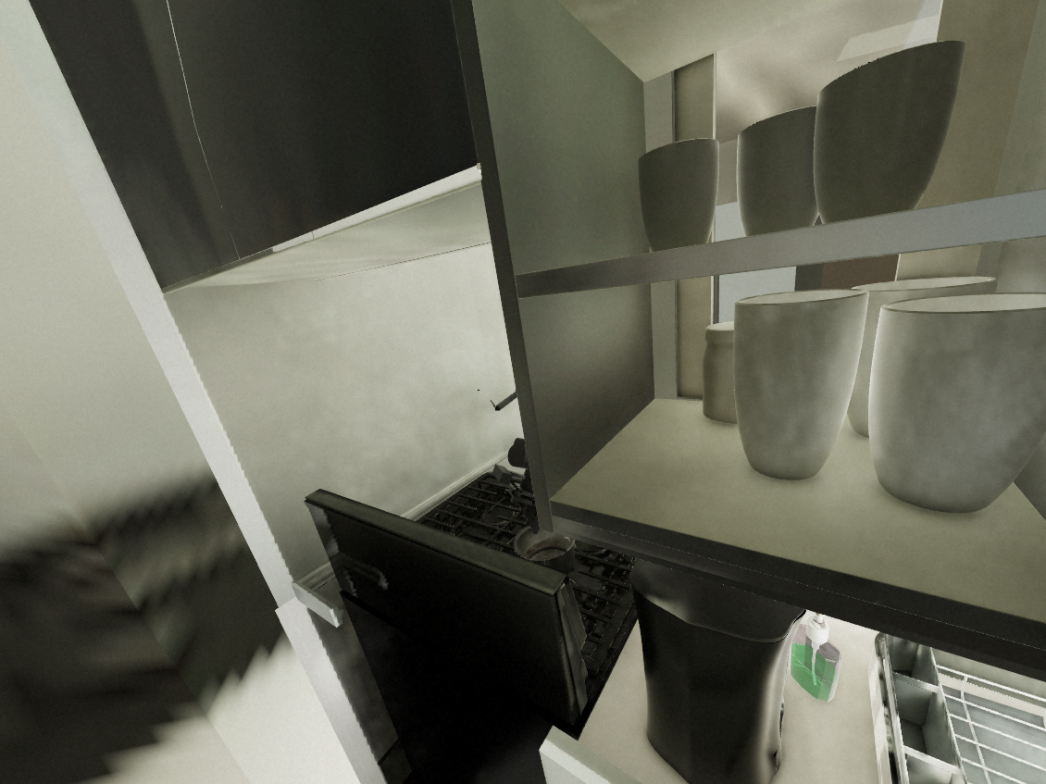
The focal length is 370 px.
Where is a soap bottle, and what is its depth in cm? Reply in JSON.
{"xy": [808, 671], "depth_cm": 61.4}
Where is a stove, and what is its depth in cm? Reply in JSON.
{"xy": [601, 651], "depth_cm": 71.5}
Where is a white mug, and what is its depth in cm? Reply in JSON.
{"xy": [934, 392], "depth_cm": 24.0}
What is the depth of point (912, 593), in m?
0.216
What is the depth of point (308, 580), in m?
1.029
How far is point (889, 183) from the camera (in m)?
0.277
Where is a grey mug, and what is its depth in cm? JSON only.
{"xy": [901, 121], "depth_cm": 26.0}
